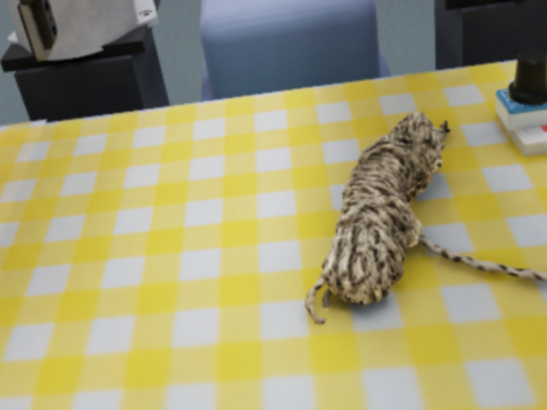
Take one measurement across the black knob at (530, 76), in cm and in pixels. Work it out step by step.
True size: about 4.0 cm
Opposite edges: (530, 49), (530, 104)
Size in the image = 104 - 49 = 55 px
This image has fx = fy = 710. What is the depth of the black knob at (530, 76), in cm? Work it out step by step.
Distance from the camera = focal length * true size / size in the image = 710 * 4.0 / 55 = 51.6 cm
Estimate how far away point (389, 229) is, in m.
0.433
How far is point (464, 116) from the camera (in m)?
0.569
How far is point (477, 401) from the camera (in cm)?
35.8
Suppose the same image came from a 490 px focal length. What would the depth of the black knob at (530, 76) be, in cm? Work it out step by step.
Distance from the camera = focal length * true size / size in the image = 490 * 4.0 / 55 = 35.6 cm
